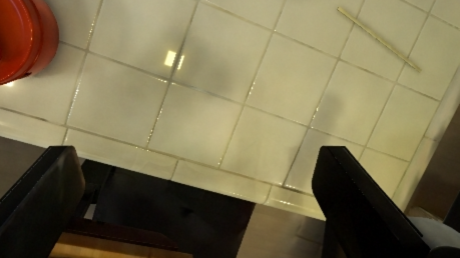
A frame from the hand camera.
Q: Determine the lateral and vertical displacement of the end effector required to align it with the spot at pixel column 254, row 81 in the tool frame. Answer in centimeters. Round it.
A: 7 centimetres to the right, 7 centimetres down
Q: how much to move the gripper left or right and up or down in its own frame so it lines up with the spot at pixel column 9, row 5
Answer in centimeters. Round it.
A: 19 centimetres to the left, 4 centimetres up
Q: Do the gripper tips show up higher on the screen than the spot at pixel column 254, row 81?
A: no
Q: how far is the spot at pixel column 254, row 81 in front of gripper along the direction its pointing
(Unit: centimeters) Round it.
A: 25 centimetres
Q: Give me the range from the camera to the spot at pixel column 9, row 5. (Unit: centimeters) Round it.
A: 25 centimetres
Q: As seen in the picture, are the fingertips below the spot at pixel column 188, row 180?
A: no
